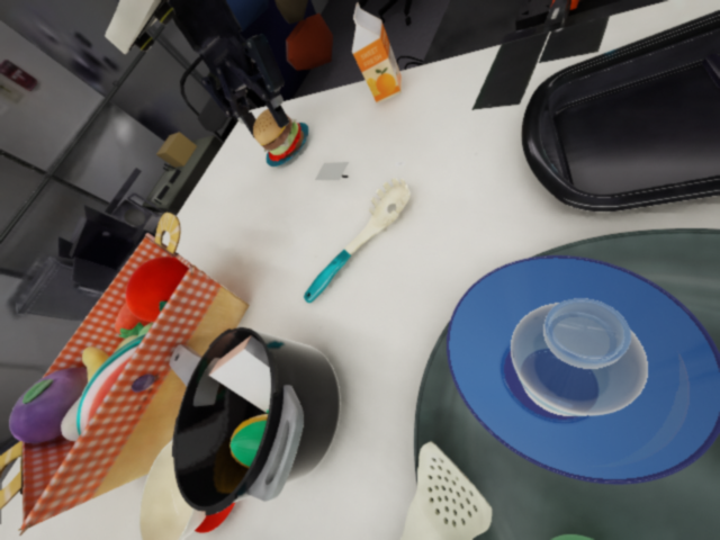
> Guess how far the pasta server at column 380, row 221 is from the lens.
Its depth is about 11.6 inches.
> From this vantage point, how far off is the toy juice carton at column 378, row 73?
Around 14.1 inches.
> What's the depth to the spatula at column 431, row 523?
5.5 inches or so.
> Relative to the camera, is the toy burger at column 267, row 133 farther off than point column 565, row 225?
Yes.
